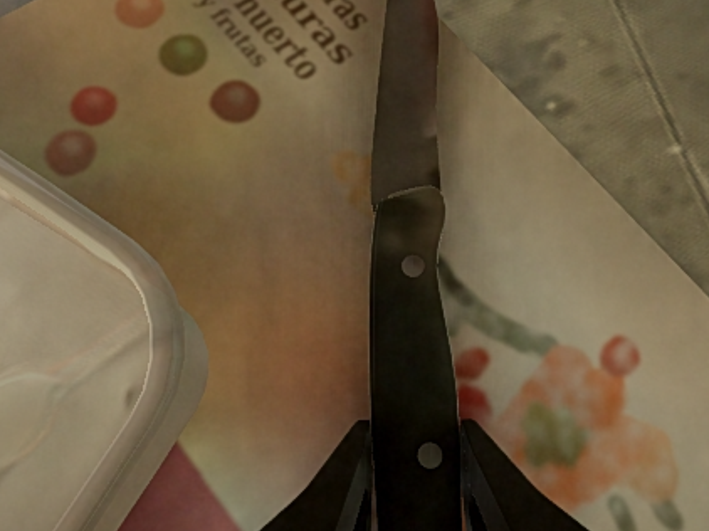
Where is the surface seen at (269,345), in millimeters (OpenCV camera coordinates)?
(-24, 24, 133)

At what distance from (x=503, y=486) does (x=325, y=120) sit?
0.124 meters

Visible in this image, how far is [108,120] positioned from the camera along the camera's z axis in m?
0.154

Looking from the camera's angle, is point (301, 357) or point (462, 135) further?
point (462, 135)

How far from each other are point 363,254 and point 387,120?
3.9cm

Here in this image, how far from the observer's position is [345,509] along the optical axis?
6.7cm

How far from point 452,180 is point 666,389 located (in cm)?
9.1

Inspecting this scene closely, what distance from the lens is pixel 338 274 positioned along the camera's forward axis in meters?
0.139

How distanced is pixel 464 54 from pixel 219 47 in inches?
3.31

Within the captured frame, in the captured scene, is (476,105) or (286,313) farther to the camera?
(476,105)

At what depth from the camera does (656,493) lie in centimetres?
11.9

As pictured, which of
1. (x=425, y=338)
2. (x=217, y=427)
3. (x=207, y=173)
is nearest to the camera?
(x=425, y=338)

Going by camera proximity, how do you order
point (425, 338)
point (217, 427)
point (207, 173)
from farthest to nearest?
point (207, 173), point (217, 427), point (425, 338)

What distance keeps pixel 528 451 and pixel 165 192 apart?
13.5 cm

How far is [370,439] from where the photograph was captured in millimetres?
103

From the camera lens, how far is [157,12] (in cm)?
16.6

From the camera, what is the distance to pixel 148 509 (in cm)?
12.0

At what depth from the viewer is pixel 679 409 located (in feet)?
0.414

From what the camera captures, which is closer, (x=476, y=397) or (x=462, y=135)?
(x=476, y=397)

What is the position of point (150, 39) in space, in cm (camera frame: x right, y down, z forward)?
(-6.8, -7.5, 16.3)

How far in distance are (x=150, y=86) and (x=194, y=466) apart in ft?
0.397

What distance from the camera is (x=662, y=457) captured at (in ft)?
0.401

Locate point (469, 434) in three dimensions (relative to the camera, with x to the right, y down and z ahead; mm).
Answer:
(24, 35, 90)
